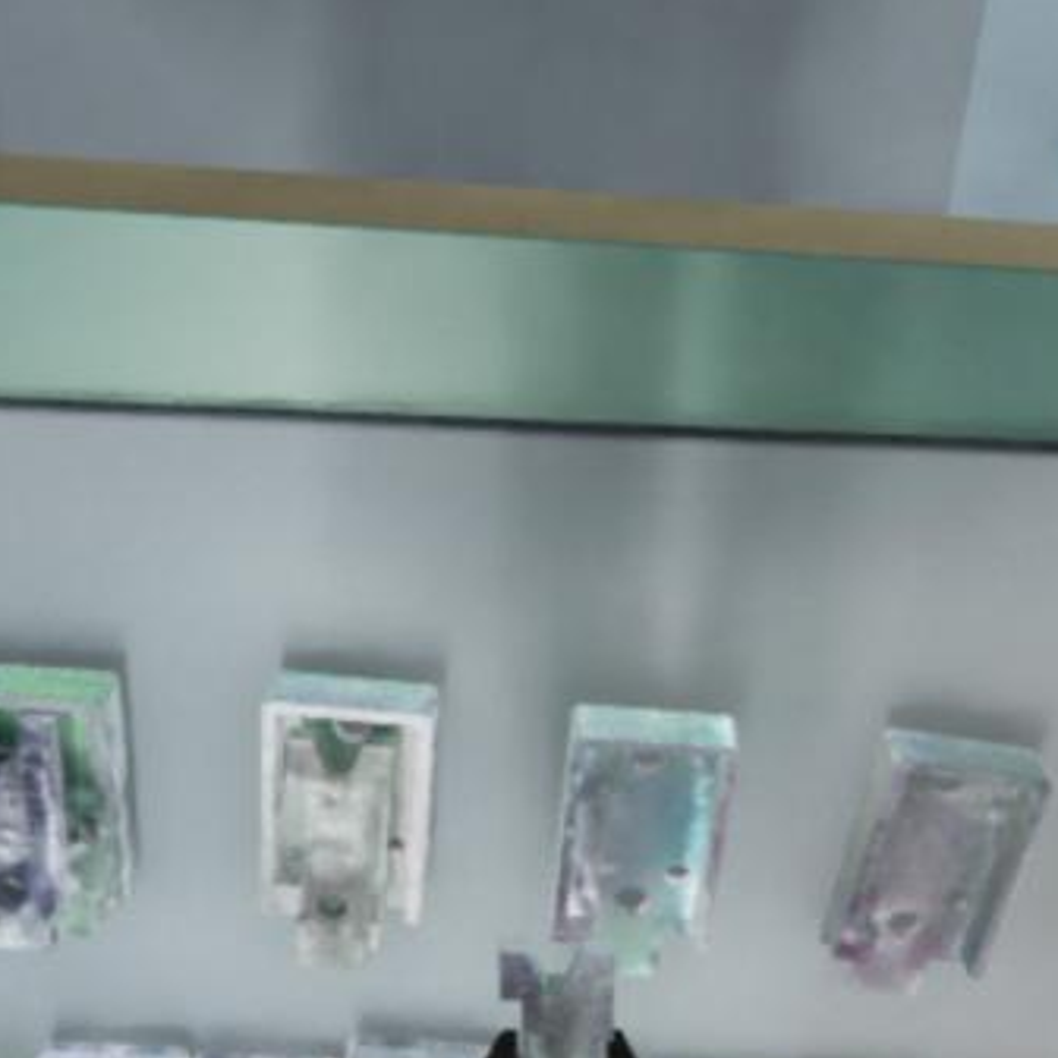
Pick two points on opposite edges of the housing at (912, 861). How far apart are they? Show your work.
True span: about 2.0 cm
Edges: (847, 841), (1013, 892)
Span in pixels = sqrt((1013 - 847)^2 + (892 - 841)^2) = 174 px
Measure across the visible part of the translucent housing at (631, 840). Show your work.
True span: about 1.9 cm
Edges: (560, 833), (723, 849)
Span in pixels = sqrt((723 - 560)^2 + (849 - 833)^2) = 164 px
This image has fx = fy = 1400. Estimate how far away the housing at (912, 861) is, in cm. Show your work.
Depth = focal length * true span / span in pixels = 1400 * 2.0 / 174 = 16.1 cm
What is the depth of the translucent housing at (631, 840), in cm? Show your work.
Depth = focal length * true span / span in pixels = 1400 * 1.9 / 164 = 16.2 cm
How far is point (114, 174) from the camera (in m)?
0.161
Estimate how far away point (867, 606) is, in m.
0.157
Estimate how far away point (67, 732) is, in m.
0.160
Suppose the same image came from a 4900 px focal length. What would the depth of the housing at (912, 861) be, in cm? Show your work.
Depth = focal length * true span / span in pixels = 4900 * 2.0 / 174 = 56.3 cm
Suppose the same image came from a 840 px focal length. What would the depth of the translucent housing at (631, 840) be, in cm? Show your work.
Depth = focal length * true span / span in pixels = 840 * 1.9 / 164 = 9.7 cm
